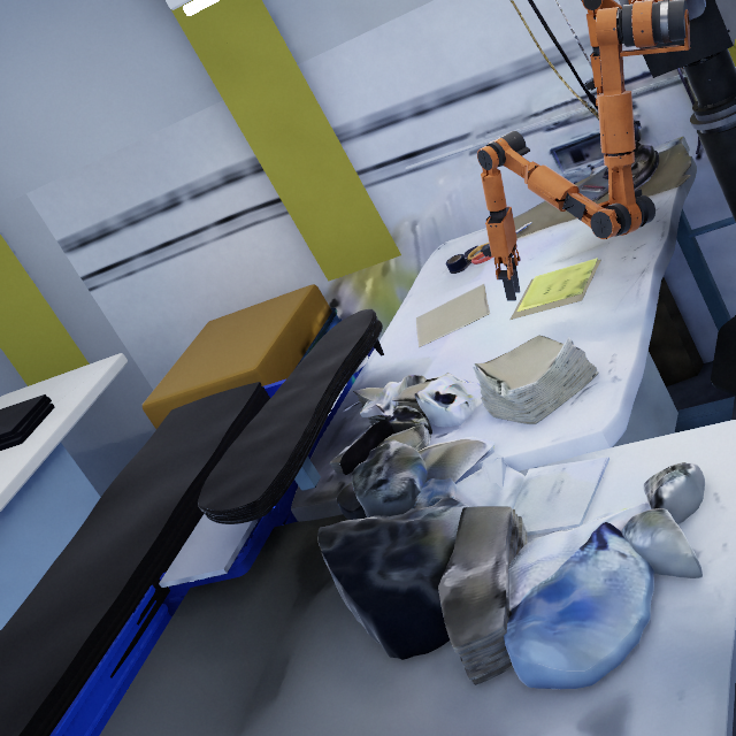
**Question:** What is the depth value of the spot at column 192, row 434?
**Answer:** 3.12 m.

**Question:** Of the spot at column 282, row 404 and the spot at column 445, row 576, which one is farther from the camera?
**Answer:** The spot at column 282, row 404.

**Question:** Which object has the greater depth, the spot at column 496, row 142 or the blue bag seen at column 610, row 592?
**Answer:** The spot at column 496, row 142.

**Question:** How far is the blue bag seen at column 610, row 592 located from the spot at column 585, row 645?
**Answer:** 0.11 m.

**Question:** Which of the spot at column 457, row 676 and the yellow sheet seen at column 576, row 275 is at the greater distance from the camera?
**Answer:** The yellow sheet seen at column 576, row 275.

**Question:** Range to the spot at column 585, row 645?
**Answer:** 1.81 m.

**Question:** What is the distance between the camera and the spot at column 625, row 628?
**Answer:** 1.81 m.

